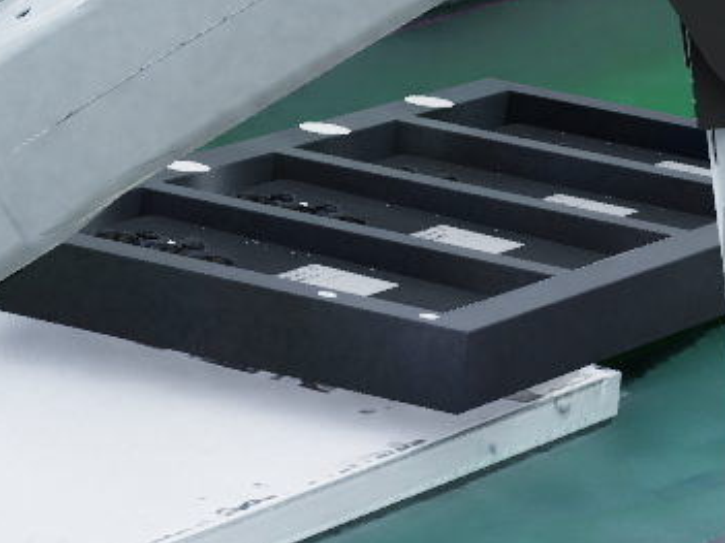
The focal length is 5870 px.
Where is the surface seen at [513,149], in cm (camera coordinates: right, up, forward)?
(6.4, 5.1, 247.8)

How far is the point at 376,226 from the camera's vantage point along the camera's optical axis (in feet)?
7.64

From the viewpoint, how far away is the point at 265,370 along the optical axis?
214.7 centimetres

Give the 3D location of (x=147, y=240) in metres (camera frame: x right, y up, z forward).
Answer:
(-0.082, 0.012, 2.243)

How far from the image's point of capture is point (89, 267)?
7.130ft

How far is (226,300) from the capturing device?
2.15 metres

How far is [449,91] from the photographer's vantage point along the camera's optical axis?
2581mm

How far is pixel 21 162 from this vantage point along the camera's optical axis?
1.39 m

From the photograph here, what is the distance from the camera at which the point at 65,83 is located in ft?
4.56

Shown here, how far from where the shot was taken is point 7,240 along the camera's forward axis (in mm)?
1396

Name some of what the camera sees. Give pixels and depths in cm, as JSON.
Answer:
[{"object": "tray", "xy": [519, 354], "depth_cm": 215.5}]
